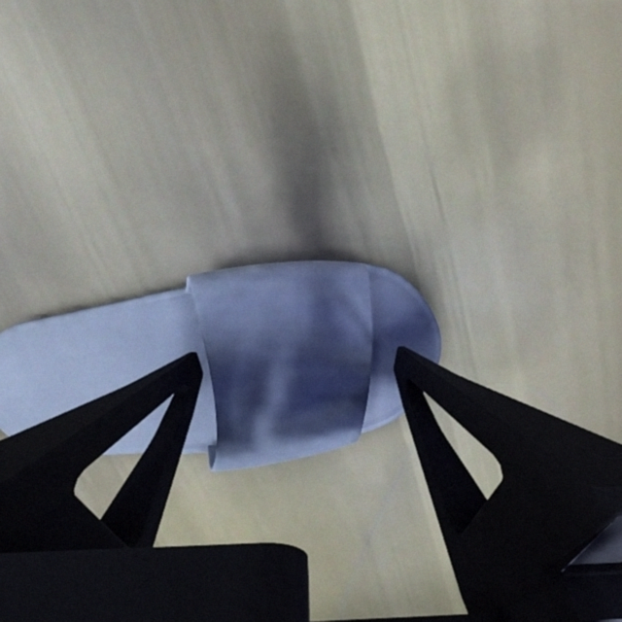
- Checking: how far is the spot at pixel (345, 524) from my camera right now?
- 17.1 centimeters.
- Is the separation between the spot at pixel (47, 204) and the camera under 6 centimeters? Return a boolean.
- False
- How much further away from here is the spot at pixel (315, 533) than the spot at pixel (145, 102)?
- 4.8 centimeters.
- What depth would a depth sensor at the camera report for the spot at pixel (17, 215)?
- 13.4 centimeters.
- how far away is the spot at pixel (17, 215) from the spot at pixel (35, 422)
- 11.5 centimeters.
- distance from camera to the spot at pixel (35, 422)?
- 14.2 centimeters.
- Say the depth of the spot at pixel (106, 381).
- 13.9 centimeters.
